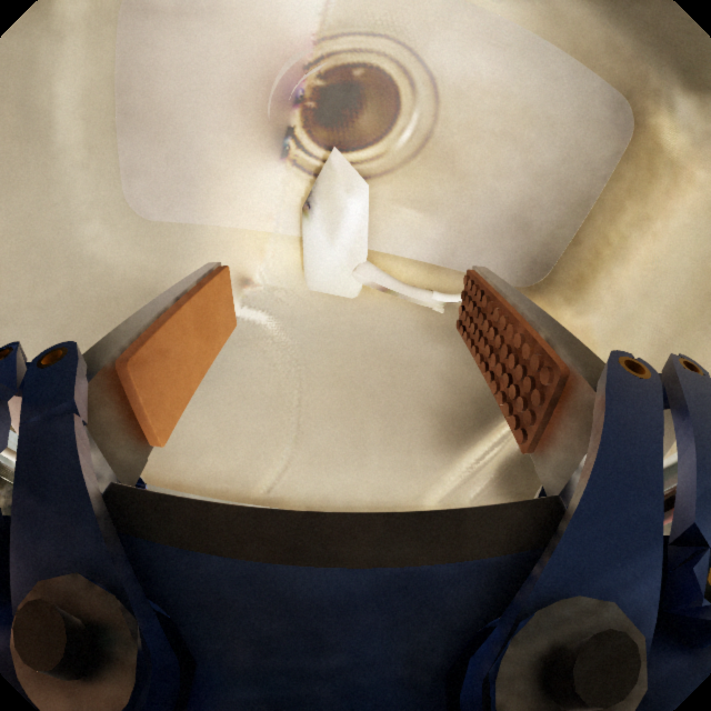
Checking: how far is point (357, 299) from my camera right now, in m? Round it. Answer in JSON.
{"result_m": 0.23}
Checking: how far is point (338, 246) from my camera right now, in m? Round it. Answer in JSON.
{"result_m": 0.20}
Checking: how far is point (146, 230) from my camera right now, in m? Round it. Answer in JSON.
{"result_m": 0.19}
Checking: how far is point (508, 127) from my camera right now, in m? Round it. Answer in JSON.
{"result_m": 0.14}
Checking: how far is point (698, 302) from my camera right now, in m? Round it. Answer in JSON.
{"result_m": 0.13}
